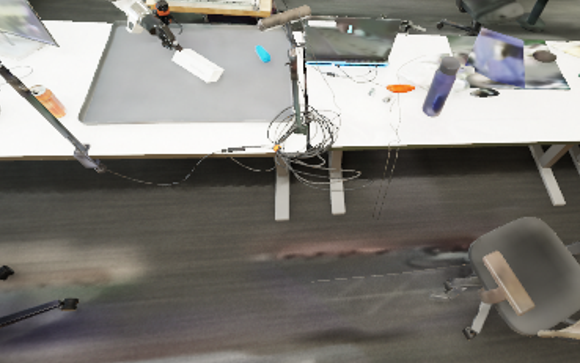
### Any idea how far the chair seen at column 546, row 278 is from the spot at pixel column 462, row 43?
128 cm.

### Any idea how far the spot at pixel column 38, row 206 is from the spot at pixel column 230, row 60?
140 cm.

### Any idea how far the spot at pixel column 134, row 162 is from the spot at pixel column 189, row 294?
94 cm.

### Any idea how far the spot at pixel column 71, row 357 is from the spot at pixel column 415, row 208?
190 cm.

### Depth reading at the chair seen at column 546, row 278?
127 cm.

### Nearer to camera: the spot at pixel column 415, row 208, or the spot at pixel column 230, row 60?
The spot at pixel column 230, row 60.

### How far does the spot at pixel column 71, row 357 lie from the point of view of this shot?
180 cm.

